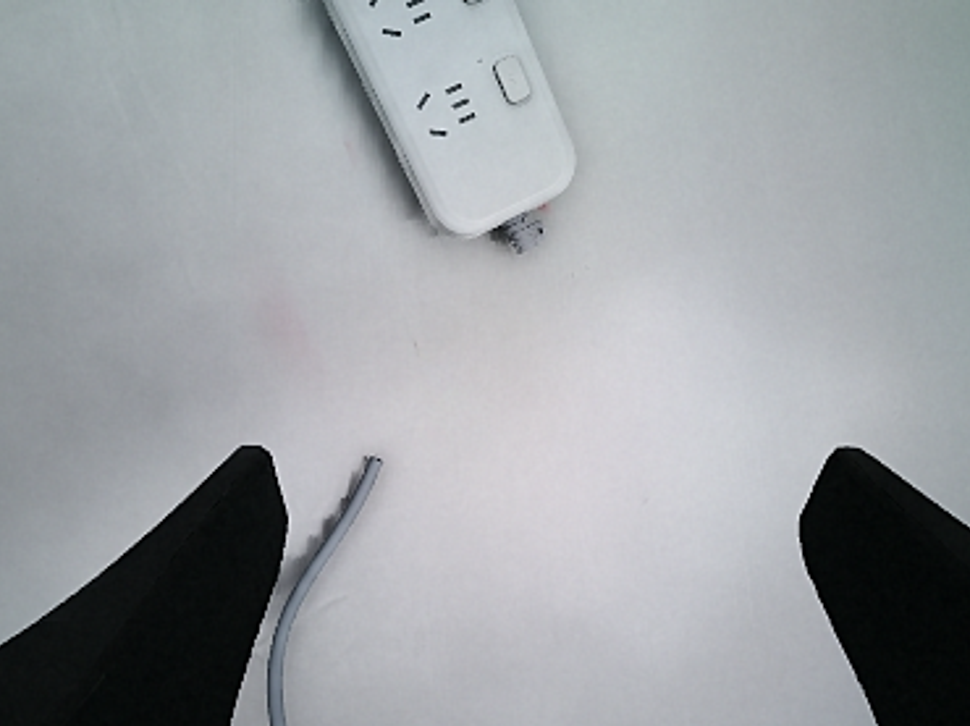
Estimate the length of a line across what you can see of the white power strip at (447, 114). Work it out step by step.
Physical size ≈ 7.3 cm
Edge pixels: (390, 142), (542, 69)
Size in pixels = √((542 - 390)² + (142 - 69)²) = 169 px
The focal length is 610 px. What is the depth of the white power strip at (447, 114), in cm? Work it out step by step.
Depth = focal length × physical size / size in pixels = 610 × 7.3 / 169 = 26.3 cm
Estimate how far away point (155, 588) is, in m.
0.077
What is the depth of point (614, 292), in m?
0.315
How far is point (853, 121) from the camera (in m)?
0.329
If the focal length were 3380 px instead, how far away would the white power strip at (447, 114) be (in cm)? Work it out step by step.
Depth = focal length × physical size / size in pixels = 3380 × 7.3 / 169 = 146.0 cm
